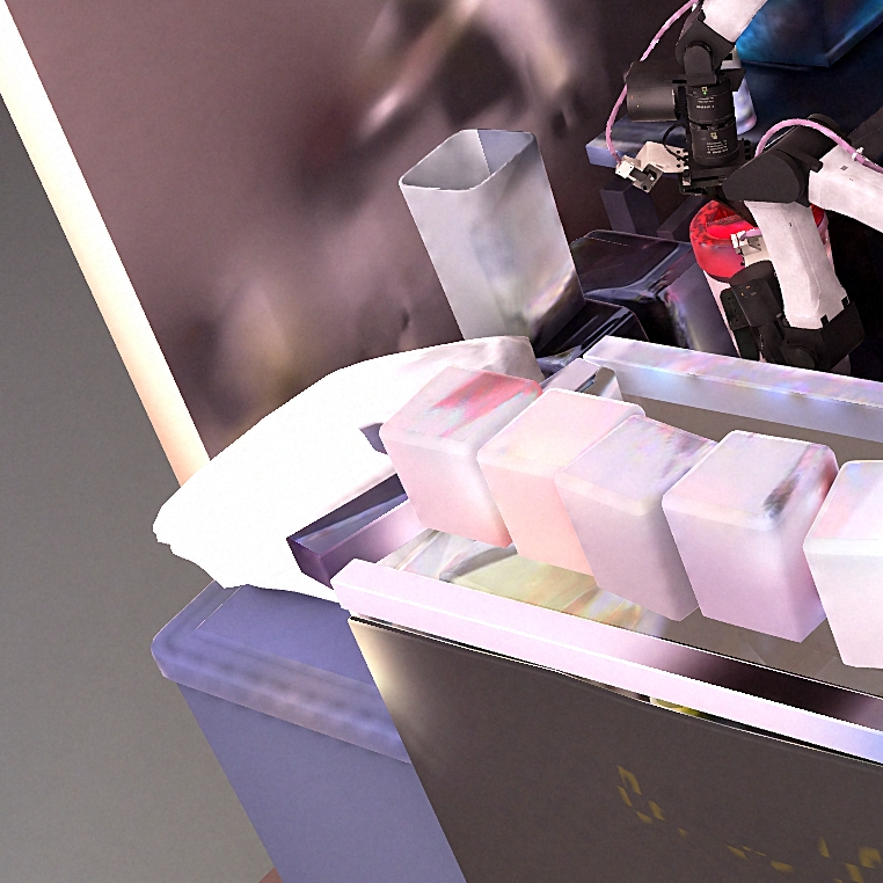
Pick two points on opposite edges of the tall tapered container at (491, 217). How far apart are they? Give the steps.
Actual span ≈ 29.3 cm
Endpoints: (455, 133), (545, 345)
Span in the image = sqrt((545 - 455)^2 + (345 - 133)^2) = 230 px
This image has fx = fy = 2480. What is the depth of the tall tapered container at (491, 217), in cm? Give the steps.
Depth = focal length * actual span / span in the image = 2480 * 29.3 / 230 = 315.9 cm
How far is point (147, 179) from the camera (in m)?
3.175
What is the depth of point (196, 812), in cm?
457.5
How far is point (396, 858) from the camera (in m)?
2.962
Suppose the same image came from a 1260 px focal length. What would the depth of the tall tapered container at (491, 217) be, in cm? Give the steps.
Depth = focal length * actual span / span in the image = 1260 * 29.3 / 230 = 160.5 cm
